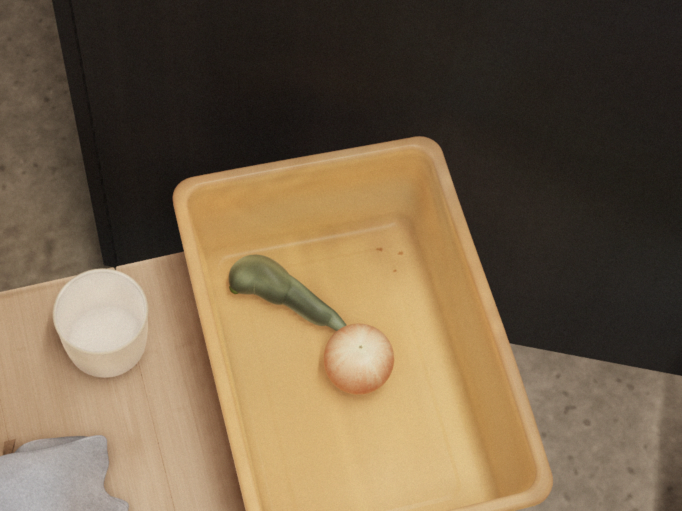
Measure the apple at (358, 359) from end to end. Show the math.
Physical size ~ 7.2 cm
Edges: (358, 323), (358, 394)
Size in the image = 394 - 323 = 71 px
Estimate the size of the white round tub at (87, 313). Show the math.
Physical size ~ 11.2 cm
Edges: (83, 272), (126, 371)
Size in the image = sqrt((126 - 83)**2 + (371 - 272)**2) = 108 px
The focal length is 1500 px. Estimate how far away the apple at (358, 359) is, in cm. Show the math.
Depth = focal length * physical size / size in the image = 1500 * 7.2 / 71 = 152.1 cm
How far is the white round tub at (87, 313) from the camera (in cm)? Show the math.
Depth = focal length * physical size / size in the image = 1500 * 11.2 / 108 = 155.6 cm
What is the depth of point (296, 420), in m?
1.540
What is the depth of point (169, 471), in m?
1.512
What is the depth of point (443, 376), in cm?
157.2
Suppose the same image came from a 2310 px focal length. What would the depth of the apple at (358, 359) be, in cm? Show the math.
Depth = focal length * physical size / size in the image = 2310 * 7.2 / 71 = 234.3 cm
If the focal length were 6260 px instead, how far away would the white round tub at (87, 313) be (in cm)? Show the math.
Depth = focal length * physical size / size in the image = 6260 * 11.2 / 108 = 649.2 cm
